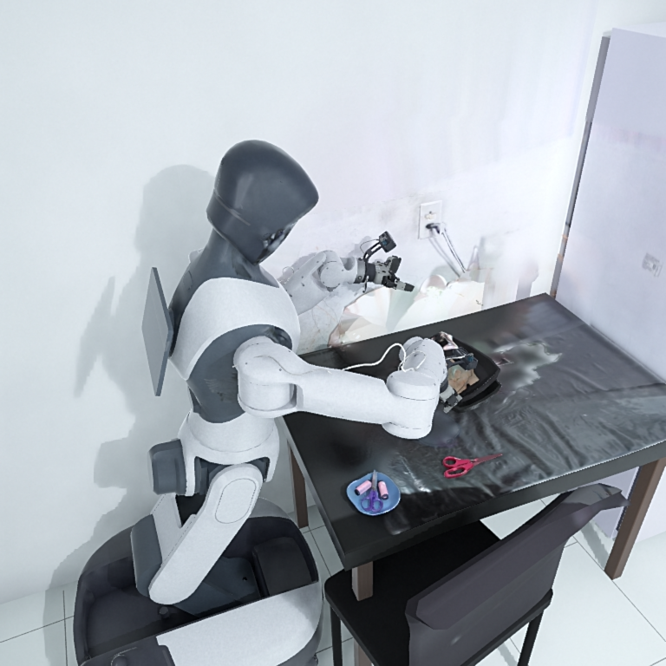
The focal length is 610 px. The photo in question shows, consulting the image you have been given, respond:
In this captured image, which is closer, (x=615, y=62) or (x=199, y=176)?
(x=199, y=176)

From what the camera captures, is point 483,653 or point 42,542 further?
point 42,542

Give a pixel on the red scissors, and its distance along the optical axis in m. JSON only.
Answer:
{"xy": [466, 463], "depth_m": 1.623}

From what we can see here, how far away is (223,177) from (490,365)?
1.015 m

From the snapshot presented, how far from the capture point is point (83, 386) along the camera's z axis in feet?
5.994

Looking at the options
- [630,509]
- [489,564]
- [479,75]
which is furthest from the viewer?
[630,509]

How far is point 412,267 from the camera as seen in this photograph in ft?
6.649

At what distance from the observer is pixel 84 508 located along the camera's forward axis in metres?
2.081

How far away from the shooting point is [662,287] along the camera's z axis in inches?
70.99

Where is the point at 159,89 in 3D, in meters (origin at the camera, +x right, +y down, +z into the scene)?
(-0.419, -0.589, 1.468)

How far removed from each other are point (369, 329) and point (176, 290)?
0.892 metres

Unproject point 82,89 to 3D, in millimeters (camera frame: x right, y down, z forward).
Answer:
(-582, -566, 1411)

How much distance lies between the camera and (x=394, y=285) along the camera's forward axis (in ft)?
5.779

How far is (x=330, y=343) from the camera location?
6.816 ft

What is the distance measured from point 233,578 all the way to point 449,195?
4.596ft

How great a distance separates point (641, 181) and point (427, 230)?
0.639 m

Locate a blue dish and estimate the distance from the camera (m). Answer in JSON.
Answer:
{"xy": [356, 501], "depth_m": 1.535}

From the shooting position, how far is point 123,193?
5.146ft

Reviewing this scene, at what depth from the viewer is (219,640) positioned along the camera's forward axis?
5.524 ft
